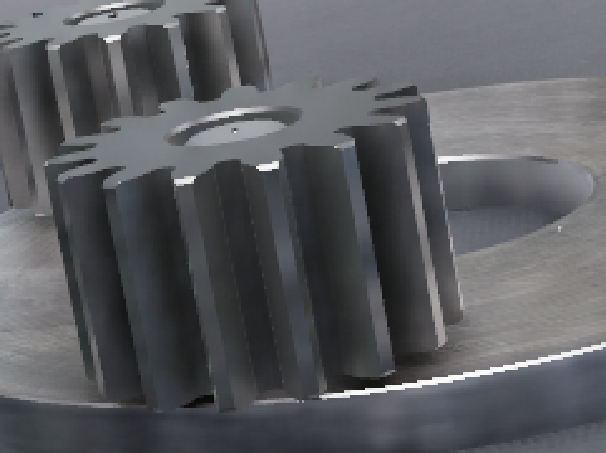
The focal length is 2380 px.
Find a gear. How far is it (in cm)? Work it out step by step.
Location: (313, 217)
Edges: (67, 283), (444, 208)
Apparent size = sqrt((444 - 67)^2 + (283 - 208)^2) = 384 px
Actual size: about 4.1 cm
Distance = focal length * actual size / apparent size = 2380 * 4.1 / 384 = 25.4 cm
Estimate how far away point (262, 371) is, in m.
0.249
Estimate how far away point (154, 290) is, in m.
0.247
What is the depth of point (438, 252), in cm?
25.8
